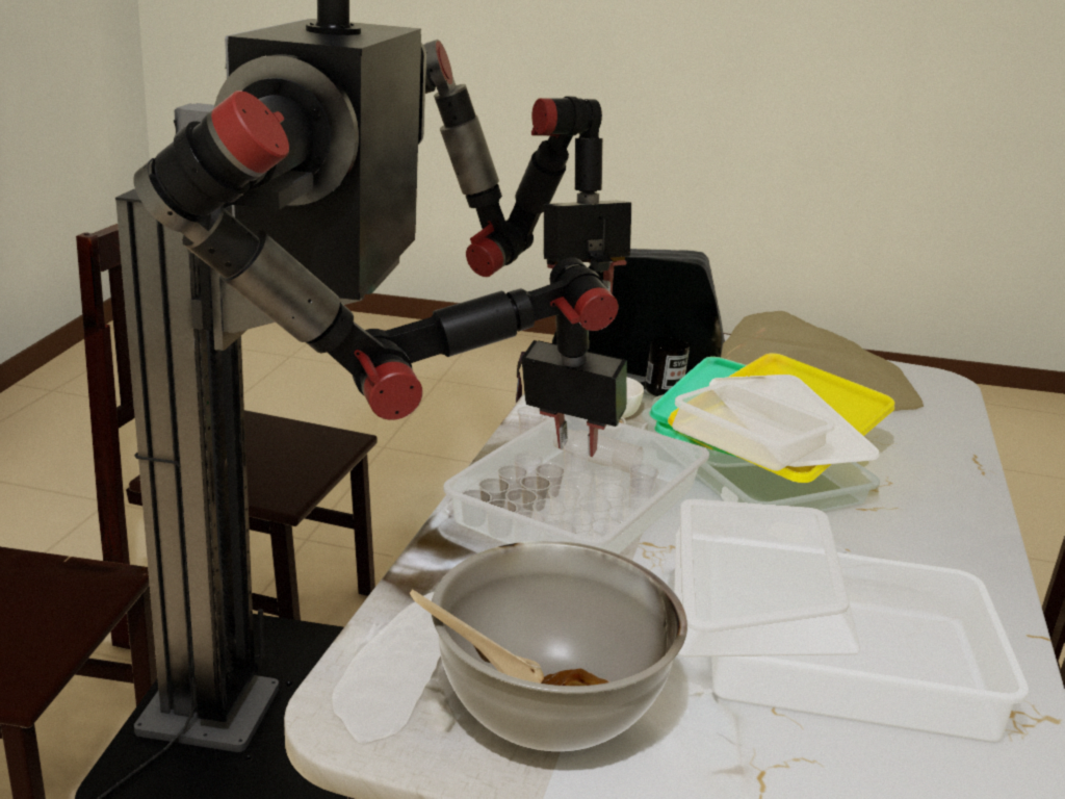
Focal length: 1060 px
What's the end-to-end length of the translucent box at pixel x=764, y=421?
[a] 0.7 feet
[b] 0.5 feet
a
Depth estimate for the white plastic container at pixel x=752, y=556, please.
[a] 4.3 feet
[b] 7.1 feet
a
